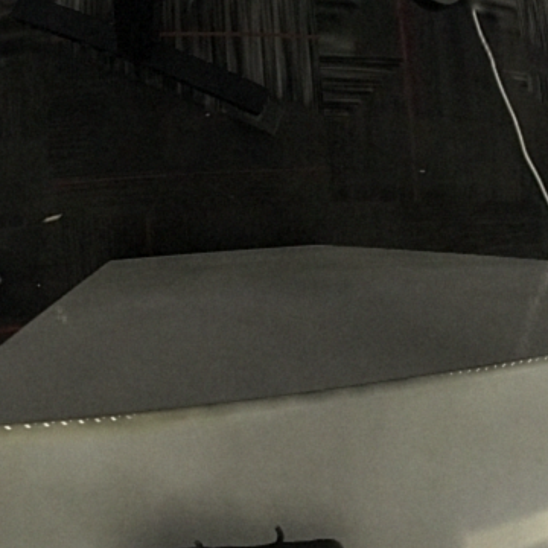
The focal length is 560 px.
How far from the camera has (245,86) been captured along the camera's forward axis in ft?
3.62

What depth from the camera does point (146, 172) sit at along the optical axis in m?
1.16

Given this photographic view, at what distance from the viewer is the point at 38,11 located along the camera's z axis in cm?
99.0

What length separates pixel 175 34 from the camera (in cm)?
114.7
